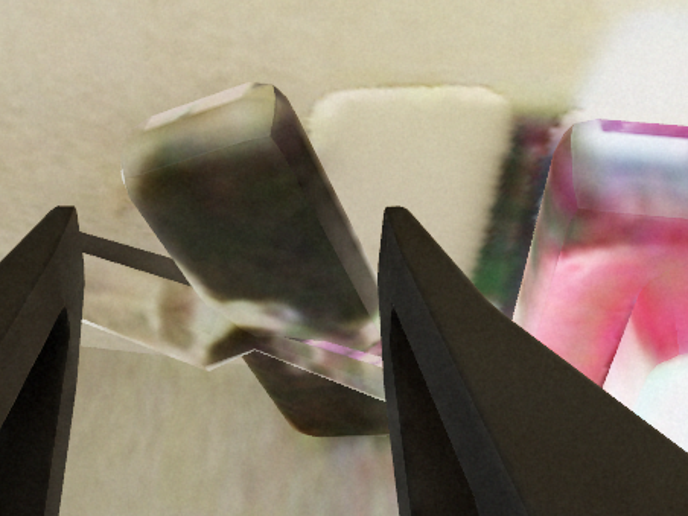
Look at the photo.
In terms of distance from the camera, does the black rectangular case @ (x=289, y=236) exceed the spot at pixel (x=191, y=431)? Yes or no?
No.
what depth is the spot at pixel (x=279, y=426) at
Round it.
That's 21 cm.
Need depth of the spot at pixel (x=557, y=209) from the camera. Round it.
About 14 cm.
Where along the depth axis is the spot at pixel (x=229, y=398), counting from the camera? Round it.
The depth is 21 cm.
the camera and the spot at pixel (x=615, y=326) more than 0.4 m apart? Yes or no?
No.
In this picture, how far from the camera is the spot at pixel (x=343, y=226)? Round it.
16 cm or so.
